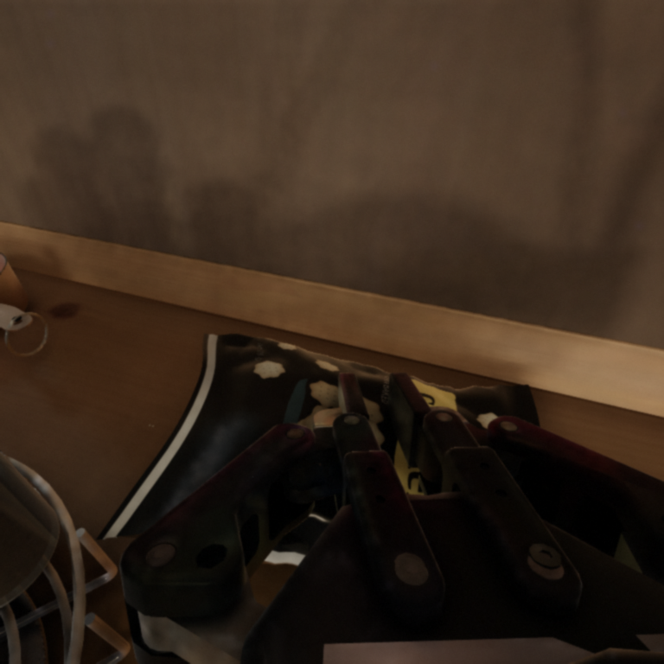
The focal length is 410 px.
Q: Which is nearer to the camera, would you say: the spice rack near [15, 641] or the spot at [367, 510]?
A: the spot at [367, 510]
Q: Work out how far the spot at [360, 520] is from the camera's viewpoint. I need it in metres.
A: 0.083 m
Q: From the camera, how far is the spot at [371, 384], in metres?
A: 0.185 m
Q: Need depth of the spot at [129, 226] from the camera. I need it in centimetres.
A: 26.9 cm
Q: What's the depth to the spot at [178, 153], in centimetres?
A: 22.6 cm
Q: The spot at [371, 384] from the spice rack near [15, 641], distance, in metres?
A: 0.154 m
